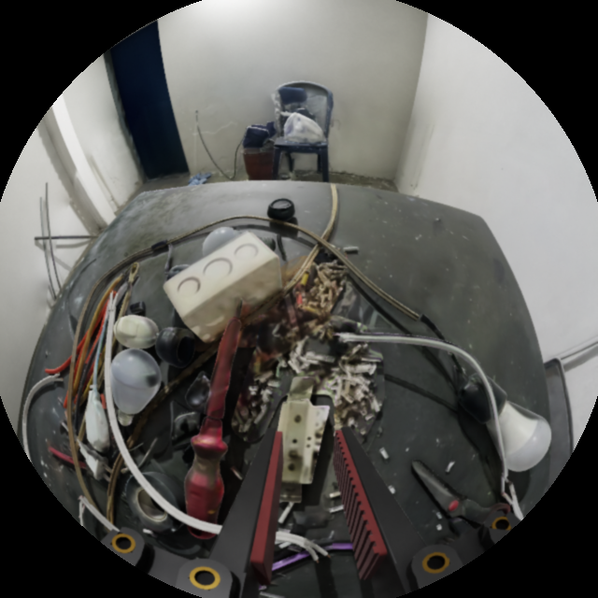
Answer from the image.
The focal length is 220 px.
Using depth, how far is the cream junction box seen at column 213, row 304 from the white socket cord seen at column 99, row 429 (meters)?
0.196 meters
Kindly provide the distance between pixel column 442, row 497 and pixel column 126, row 407. (Unit: meters)
0.303 meters
Out of pixel column 327, row 285 and the cream rectangular block seen at column 305, row 423, which one is the farther away?
Pixel column 327, row 285
Let me know the depth of the white socket cord seen at column 99, row 429. (Unit: meters)
0.127 meters
For this image, determine the depth of the cream junction box seen at column 213, row 304. (Unit: meters)
0.166 meters
Tell me how far into the scene the red screwdriver seen at column 208, row 477 sits, measured from the camera. (Unit: meters)
0.110 meters
From where this photo was taken, how far away is the light bulb seen at column 143, row 380 (meters)?
0.142 meters
